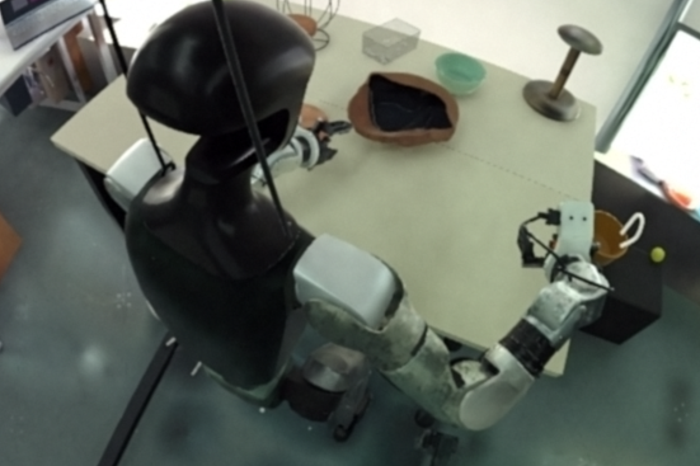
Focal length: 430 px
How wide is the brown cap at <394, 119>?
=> about 0.231 m
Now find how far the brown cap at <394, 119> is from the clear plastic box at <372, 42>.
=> about 0.259 m
